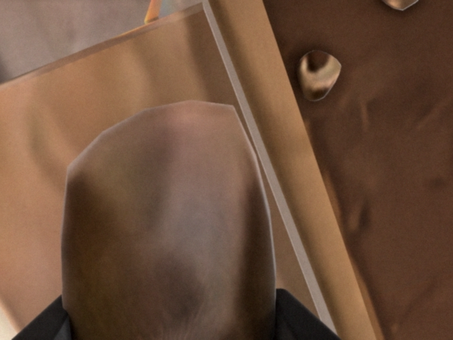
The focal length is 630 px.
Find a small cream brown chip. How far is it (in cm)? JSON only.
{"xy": [315, 72], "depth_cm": 37.9}
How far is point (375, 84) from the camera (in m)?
0.403
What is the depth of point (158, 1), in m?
0.179
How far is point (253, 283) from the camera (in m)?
0.094
